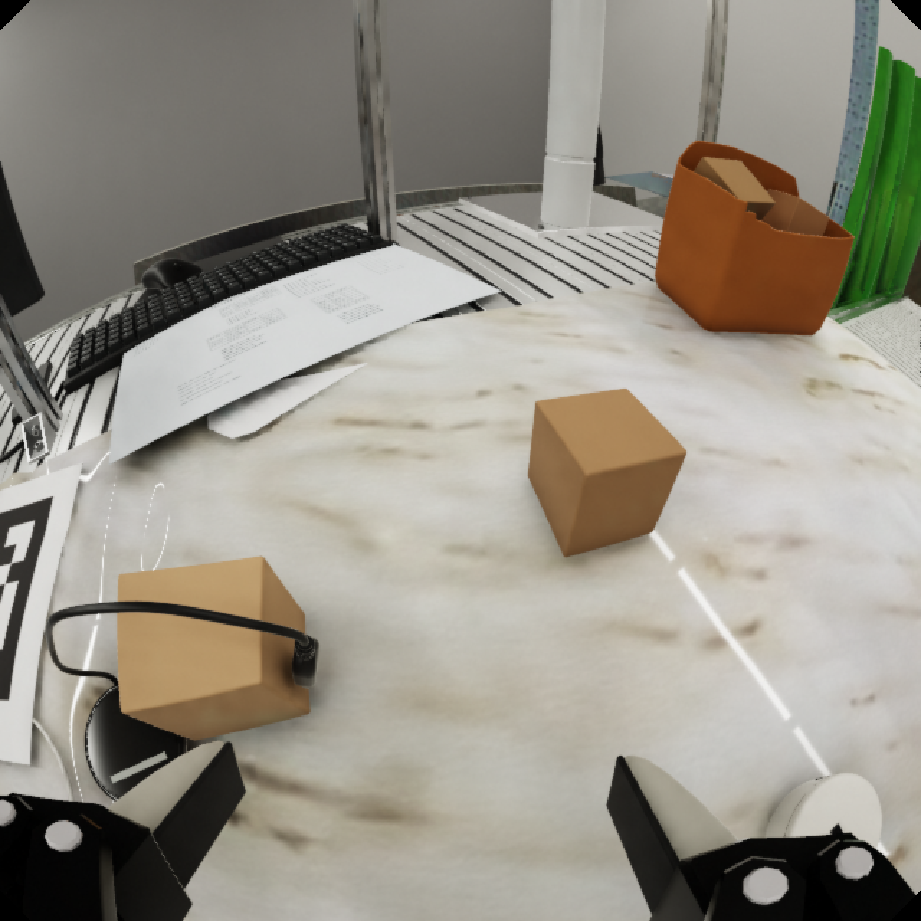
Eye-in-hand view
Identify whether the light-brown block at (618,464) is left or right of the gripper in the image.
Right
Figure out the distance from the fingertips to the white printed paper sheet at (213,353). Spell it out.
Thirty-five centimetres
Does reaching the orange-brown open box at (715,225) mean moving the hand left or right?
Right
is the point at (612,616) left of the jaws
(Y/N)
N
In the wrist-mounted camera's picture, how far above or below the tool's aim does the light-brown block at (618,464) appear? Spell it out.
Seven centimetres up
